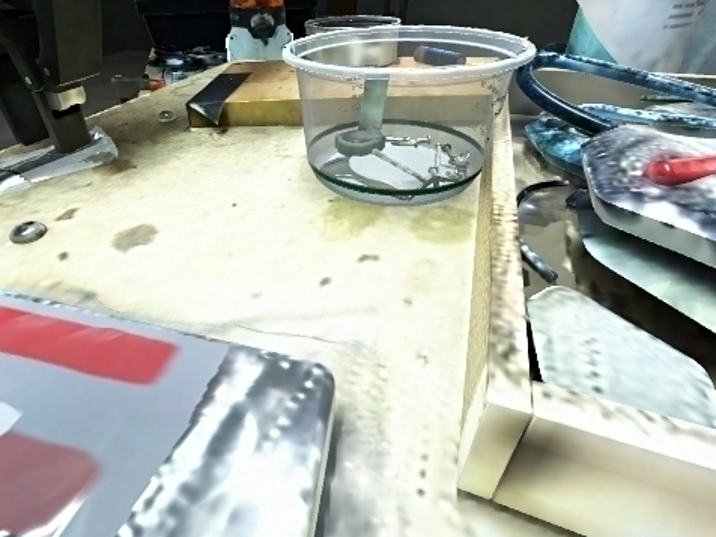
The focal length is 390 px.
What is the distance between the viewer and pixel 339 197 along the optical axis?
200 millimetres

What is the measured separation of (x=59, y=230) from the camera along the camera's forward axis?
167mm

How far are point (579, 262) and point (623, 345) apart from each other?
0.050 m

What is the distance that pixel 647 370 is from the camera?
102 millimetres

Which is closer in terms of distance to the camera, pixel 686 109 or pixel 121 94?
pixel 686 109

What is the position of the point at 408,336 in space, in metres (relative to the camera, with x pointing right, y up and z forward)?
(0.015, -0.021, 0.132)

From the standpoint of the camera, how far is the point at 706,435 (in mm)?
71

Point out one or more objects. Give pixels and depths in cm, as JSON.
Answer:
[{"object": "dark blue curved band", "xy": [596, 118], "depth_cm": 16.1}, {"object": "clear plastic container", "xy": [361, 109], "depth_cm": 15.8}]

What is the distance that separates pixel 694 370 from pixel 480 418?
61 millimetres

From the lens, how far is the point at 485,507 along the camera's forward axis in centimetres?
9.6

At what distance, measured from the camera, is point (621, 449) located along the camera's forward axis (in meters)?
0.070

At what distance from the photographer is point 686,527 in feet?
0.255

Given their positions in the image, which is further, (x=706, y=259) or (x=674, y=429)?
(x=706, y=259)

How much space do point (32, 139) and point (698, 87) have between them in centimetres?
36.2

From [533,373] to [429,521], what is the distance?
1.80 inches

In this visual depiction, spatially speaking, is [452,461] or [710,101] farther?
[710,101]

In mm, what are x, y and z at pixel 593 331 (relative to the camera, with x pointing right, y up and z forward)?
(59, -15, 110)

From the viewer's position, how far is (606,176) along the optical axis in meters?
0.124
